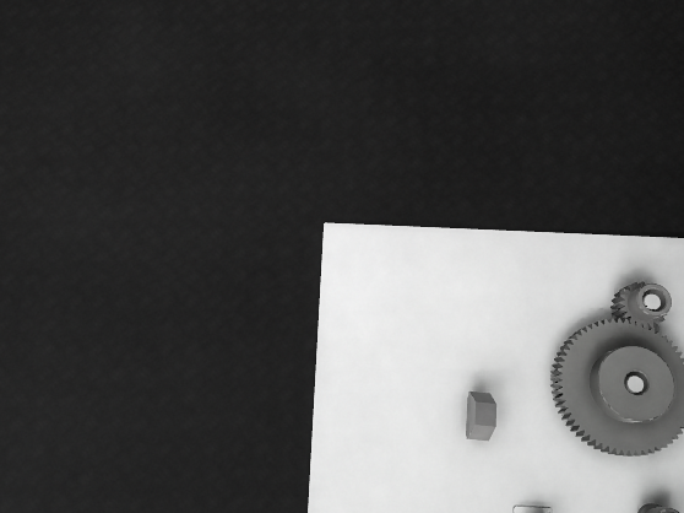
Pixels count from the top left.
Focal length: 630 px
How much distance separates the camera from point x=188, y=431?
11.7 inches

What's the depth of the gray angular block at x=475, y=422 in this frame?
10.6 inches

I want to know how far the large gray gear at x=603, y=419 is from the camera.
11.2 inches

